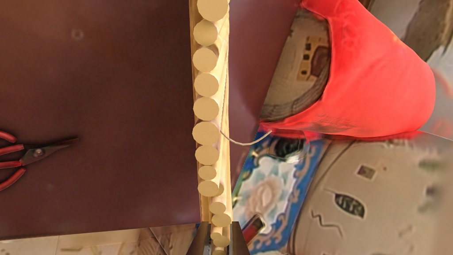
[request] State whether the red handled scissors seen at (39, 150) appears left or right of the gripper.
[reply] left
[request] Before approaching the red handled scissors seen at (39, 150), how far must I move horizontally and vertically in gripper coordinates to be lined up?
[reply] 266 millimeters left; 34 millimeters up
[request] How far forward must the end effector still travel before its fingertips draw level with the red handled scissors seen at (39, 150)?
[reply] around 217 millimeters
